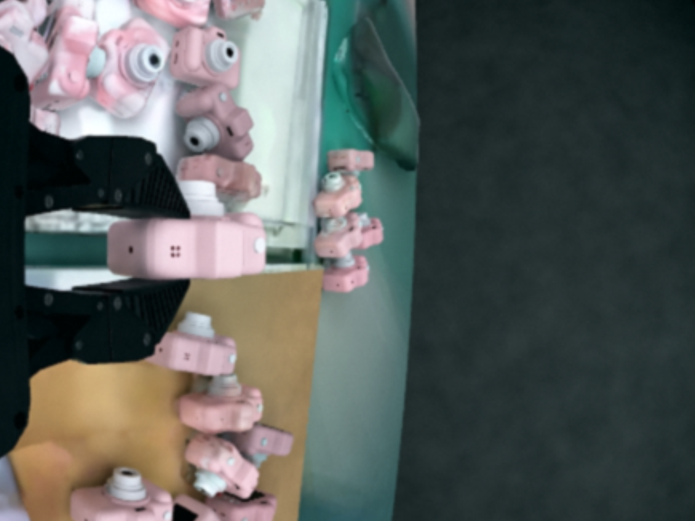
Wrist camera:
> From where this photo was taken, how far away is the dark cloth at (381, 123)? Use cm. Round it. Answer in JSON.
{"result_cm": 74}
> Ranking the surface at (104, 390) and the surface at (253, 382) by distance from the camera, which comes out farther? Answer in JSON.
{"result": "surface at (253, 382)"}
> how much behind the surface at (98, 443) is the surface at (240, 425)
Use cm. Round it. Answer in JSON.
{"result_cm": 8}
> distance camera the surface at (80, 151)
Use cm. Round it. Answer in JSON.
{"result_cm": 11}
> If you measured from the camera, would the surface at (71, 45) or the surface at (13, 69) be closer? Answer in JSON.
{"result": "surface at (13, 69)"}
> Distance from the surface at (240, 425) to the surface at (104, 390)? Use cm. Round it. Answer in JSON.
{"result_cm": 13}
